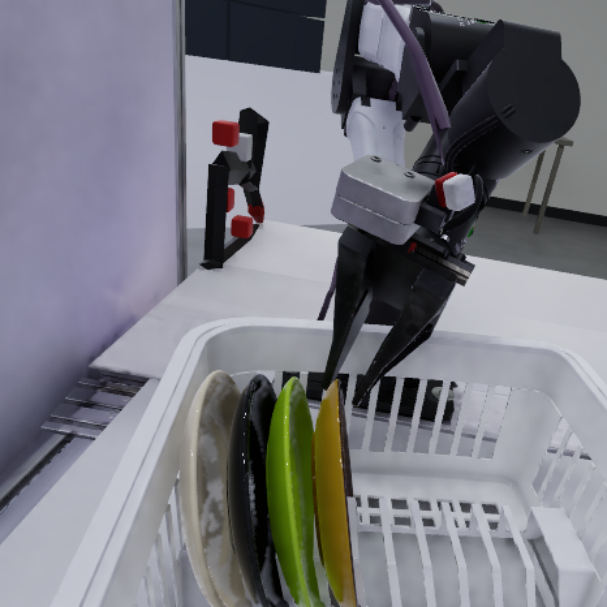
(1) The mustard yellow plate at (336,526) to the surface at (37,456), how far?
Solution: 13.4 inches
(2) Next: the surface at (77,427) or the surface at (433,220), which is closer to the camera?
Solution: The surface at (433,220)
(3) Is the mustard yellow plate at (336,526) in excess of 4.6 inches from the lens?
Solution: Yes
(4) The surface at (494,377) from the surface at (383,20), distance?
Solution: 13.5 inches
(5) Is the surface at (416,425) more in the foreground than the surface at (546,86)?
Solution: No
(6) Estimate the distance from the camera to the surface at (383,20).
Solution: 20.3 inches
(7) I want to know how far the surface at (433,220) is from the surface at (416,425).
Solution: 9.8 inches
